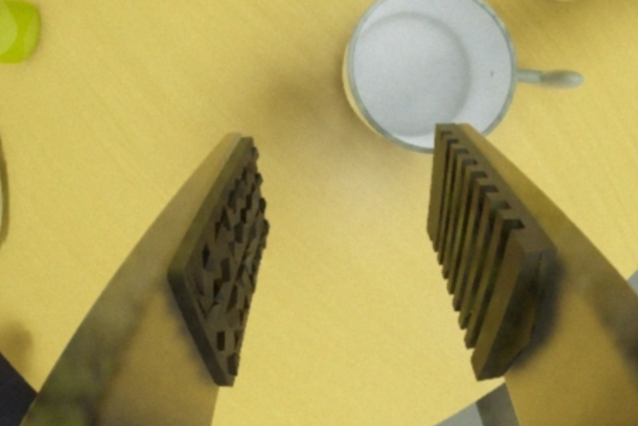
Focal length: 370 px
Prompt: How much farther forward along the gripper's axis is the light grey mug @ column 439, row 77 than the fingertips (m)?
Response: Approximately 0.178 metres.

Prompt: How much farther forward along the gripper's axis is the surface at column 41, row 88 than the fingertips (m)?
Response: Approximately 0.212 metres.

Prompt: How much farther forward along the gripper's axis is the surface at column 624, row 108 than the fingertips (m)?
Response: Approximately 0.174 metres.

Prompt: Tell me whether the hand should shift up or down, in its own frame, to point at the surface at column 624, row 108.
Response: Down.

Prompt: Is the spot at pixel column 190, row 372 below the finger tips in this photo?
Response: Yes.

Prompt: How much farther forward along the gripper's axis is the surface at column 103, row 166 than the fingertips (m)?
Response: Approximately 0.189 metres.

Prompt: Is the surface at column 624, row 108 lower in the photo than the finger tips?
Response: No.

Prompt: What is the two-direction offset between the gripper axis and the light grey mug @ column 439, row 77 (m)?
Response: Right 0.068 metres; down 0.015 metres.

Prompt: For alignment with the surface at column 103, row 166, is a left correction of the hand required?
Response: Yes.

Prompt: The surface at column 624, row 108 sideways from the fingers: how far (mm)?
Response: Right 239 millimetres.

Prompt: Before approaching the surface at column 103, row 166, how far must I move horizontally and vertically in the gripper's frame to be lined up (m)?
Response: Left 0.204 metres; down 0.083 metres.

